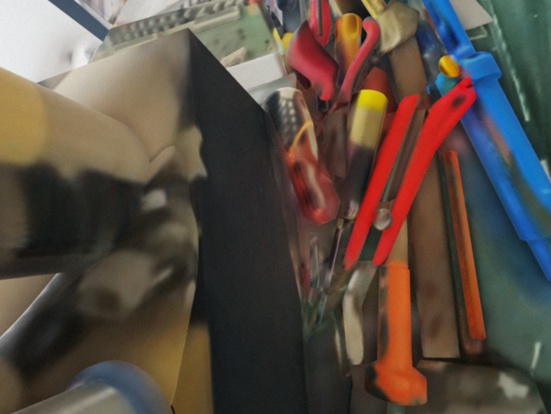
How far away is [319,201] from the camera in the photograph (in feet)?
0.71

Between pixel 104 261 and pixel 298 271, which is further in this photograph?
pixel 298 271

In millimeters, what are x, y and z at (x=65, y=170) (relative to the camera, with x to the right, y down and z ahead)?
(-69, -12, 102)

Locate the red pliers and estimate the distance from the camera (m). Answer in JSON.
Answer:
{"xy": [366, 271], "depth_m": 0.238}

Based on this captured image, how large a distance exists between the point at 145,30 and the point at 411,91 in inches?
9.32

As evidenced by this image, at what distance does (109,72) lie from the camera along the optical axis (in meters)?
0.15

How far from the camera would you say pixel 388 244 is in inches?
9.04

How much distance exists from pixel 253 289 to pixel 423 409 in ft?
0.56

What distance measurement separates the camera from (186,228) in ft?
0.41

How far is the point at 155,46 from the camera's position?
14.7 centimetres

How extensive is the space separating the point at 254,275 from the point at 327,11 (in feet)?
0.78

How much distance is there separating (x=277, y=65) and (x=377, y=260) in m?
0.18

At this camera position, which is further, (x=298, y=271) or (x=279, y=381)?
(x=298, y=271)

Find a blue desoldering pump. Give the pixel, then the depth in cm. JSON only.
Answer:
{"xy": [484, 120], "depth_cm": 21.2}

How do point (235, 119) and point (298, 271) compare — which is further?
point (298, 271)

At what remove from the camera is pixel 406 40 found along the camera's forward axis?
0.833 feet

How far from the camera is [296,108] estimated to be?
0.743 ft

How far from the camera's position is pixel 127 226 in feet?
0.43

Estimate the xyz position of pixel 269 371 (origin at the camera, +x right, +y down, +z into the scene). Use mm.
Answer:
(-3, 93, 174)
